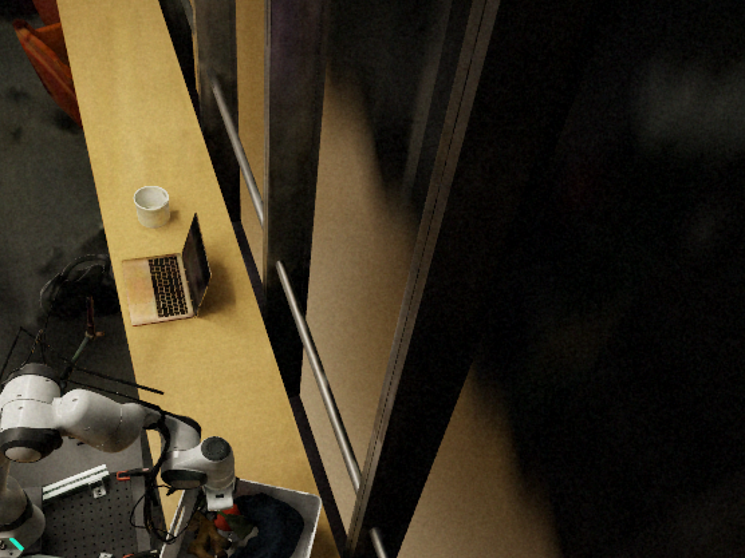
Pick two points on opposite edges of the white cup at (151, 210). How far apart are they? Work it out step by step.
True size ≈ 16.1 cm
Opposite edges: (150, 186), (153, 228)
Size in pixels = √((153 - 150)² + (228 - 186)²) = 42 px
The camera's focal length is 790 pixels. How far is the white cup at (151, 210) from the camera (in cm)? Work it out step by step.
Depth = focal length × true size / size in pixels = 790 × 16.1 / 42 = 302.8 cm
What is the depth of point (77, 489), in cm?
227.6
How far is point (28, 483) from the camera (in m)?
2.31
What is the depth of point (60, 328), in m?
3.54
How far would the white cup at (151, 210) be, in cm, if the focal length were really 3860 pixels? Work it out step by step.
Depth = focal length × true size / size in pixels = 3860 × 16.1 / 42 = 1479.7 cm
